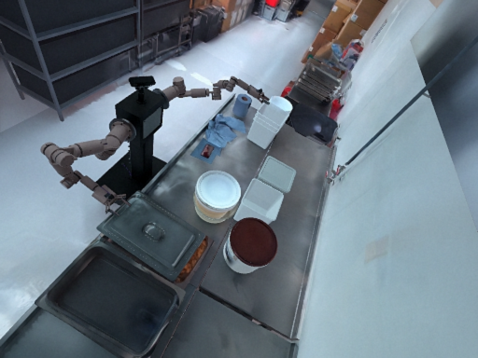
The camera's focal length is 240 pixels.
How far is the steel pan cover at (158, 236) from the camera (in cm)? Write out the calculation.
Real size ≈ 50.9 cm
Edges: (117, 208), (190, 259)
Size in the image = √((190 − 117)² + (259 − 208)²) = 89 px
Distance from the camera = focal length × real size / size in the image = 240 × 50.9 / 89 = 137.3 cm
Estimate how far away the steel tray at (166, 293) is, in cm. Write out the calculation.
Real size ≈ 20.9 cm
Edges: (139, 275), (173, 297)
Size in the image = √((173 − 139)² + (297 − 275)²) = 40 px
Distance from the camera = focal length × real size / size in the image = 240 × 20.9 / 40 = 125.4 cm
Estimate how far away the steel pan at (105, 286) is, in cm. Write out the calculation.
Real size ≈ 53.0 cm
Edges: (63, 270), (165, 330)
Size in the image = √((165 − 63)² + (330 − 270)²) = 118 px
Distance from the camera = focal length × real size / size in the image = 240 × 53.0 / 118 = 107.8 cm
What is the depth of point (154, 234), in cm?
132.5
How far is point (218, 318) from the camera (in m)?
1.25
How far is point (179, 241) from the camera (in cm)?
134.5
